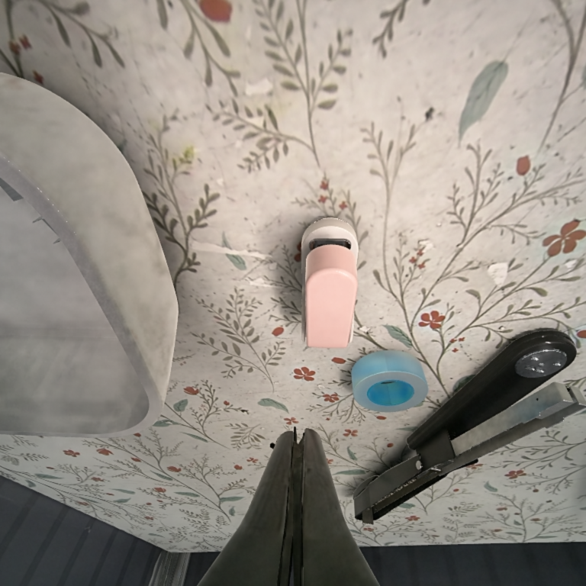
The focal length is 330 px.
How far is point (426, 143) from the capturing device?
13.5 cm

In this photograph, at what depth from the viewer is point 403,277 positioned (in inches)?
7.07

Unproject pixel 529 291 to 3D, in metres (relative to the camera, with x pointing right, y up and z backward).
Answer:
(0.128, 0.001, -0.181)

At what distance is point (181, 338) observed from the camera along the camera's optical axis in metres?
0.223

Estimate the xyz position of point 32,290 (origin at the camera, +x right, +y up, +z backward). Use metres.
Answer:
(-0.153, 0.002, -0.196)

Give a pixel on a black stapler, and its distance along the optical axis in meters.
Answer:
[446,436], 0.252 meters

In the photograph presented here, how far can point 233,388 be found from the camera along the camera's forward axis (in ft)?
0.851

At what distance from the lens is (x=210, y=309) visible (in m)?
0.204

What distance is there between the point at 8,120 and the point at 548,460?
1.400 feet

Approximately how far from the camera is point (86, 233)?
9.5cm

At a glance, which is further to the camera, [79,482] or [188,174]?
[79,482]

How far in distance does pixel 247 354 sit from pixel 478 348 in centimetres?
15.2

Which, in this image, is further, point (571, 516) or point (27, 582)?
point (27, 582)

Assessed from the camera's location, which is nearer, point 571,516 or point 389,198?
point 389,198

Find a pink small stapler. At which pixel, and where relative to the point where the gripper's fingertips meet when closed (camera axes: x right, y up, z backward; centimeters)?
[336,304], offset (1.7, 4.1, -4.4)

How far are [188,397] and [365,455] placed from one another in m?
0.180

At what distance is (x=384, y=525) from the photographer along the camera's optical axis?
0.454 metres

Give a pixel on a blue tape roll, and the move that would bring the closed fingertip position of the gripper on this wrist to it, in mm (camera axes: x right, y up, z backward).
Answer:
(388,370), offset (58, -2, -109)

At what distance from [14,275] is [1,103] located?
0.133 m

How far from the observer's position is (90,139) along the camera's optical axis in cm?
11.4
